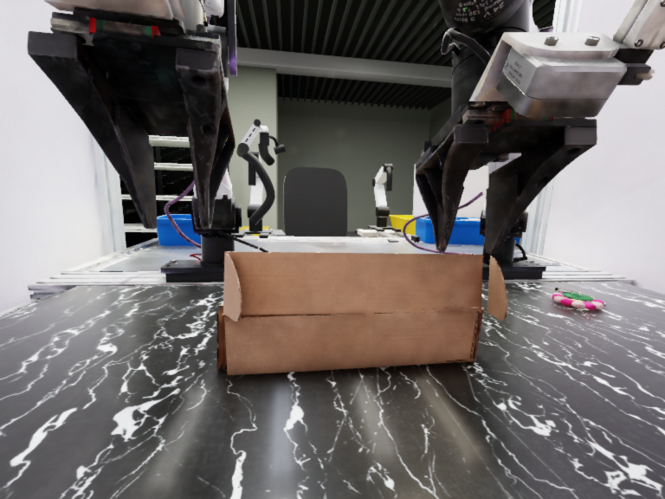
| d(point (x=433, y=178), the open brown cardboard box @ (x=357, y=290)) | 5.0 inches. |
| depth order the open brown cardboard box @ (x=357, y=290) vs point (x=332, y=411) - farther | The open brown cardboard box @ (x=357, y=290). |
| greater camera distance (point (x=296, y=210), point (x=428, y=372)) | Point (x=296, y=210). |
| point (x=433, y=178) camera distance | 10.8 inches. |
